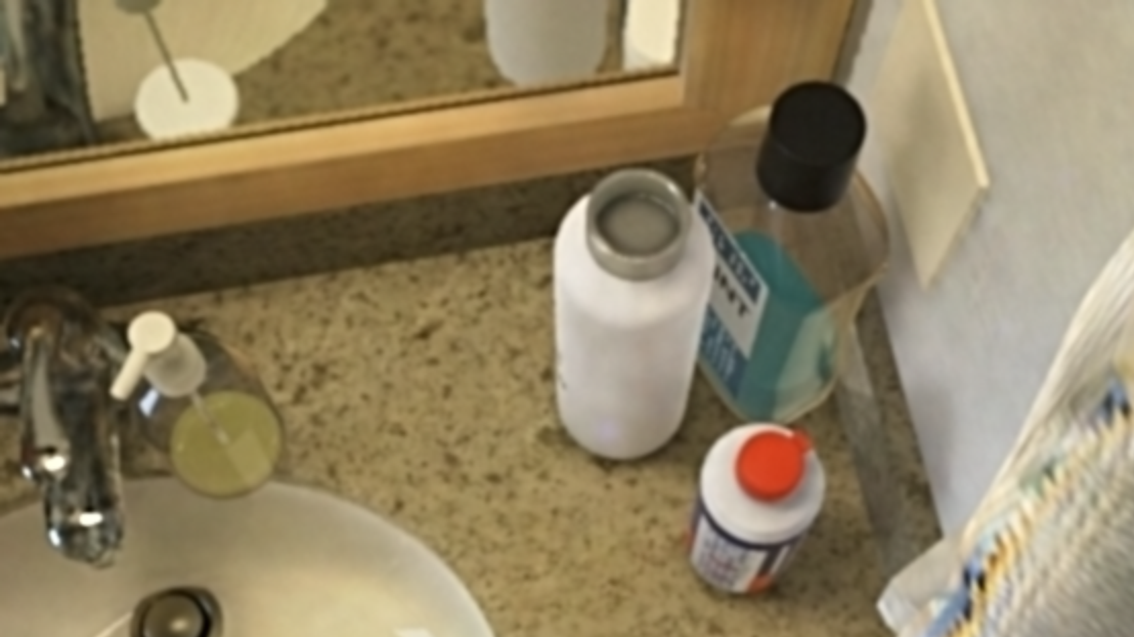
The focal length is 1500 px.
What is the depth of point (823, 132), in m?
0.678
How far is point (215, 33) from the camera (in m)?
0.710
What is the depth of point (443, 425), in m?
0.906
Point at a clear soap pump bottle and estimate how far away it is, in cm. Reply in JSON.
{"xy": [170, 398], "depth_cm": 77.2}
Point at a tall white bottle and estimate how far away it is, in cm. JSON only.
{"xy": [635, 312], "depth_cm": 70.6}
